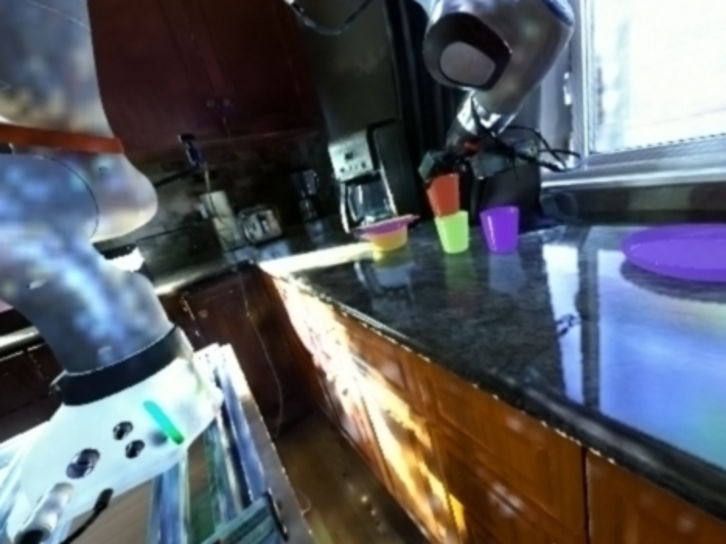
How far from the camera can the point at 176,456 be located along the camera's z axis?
41.6 centimetres

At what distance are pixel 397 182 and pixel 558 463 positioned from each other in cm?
78.9

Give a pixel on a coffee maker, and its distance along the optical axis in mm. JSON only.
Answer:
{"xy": [364, 196], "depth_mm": 915}

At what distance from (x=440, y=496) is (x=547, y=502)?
0.346 metres

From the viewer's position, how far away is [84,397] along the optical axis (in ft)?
1.294

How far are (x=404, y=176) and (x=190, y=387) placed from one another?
789 mm

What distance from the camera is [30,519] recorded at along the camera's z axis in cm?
36.1

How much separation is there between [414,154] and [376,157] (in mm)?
247

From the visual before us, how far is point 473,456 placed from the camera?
1.441ft

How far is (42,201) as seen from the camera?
1.066ft

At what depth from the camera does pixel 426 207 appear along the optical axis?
108.6 cm

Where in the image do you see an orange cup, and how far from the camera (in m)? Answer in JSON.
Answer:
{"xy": [440, 193], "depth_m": 0.582}

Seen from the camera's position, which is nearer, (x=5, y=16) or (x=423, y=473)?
(x=5, y=16)

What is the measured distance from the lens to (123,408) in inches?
15.84

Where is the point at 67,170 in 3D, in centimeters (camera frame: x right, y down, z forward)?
(-31.5, -11.9, 36.1)

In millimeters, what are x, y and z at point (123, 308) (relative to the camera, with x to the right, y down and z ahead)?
(-274, 38, 394)

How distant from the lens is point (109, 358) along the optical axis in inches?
15.49

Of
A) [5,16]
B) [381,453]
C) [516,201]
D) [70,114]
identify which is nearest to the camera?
[5,16]

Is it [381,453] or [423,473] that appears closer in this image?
[423,473]

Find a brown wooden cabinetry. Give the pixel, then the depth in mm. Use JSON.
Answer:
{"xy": [504, 504], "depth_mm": 415}
